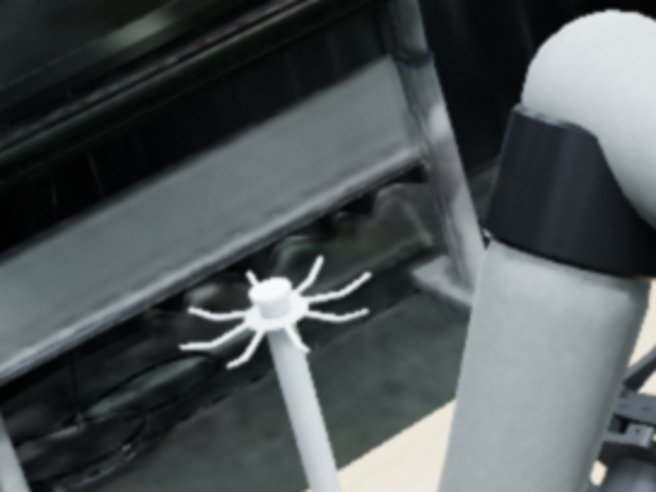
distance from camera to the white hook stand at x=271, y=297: 1.59 meters
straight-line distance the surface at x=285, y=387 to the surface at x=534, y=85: 0.45 meters
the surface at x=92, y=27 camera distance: 2.91 meters
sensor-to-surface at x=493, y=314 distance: 1.23 meters
